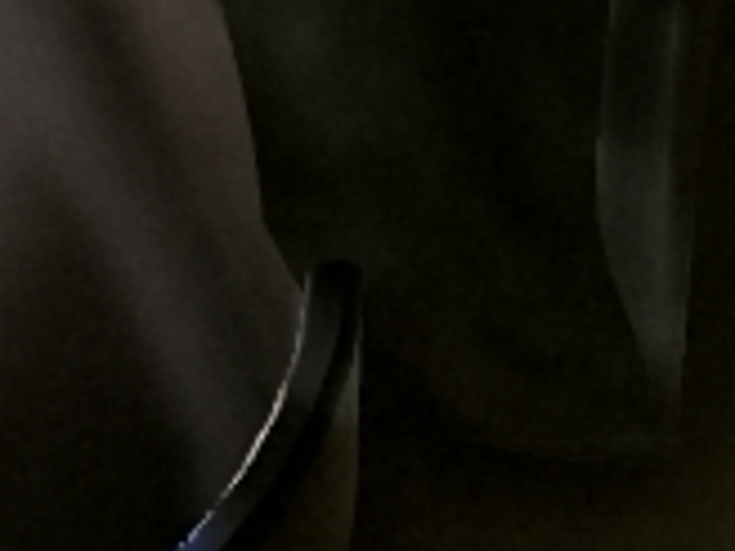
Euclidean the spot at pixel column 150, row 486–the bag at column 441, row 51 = 6.9 cm
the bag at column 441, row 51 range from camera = 26.5 cm
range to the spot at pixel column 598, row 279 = 28.3 cm
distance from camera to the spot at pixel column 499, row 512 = 31.6 cm
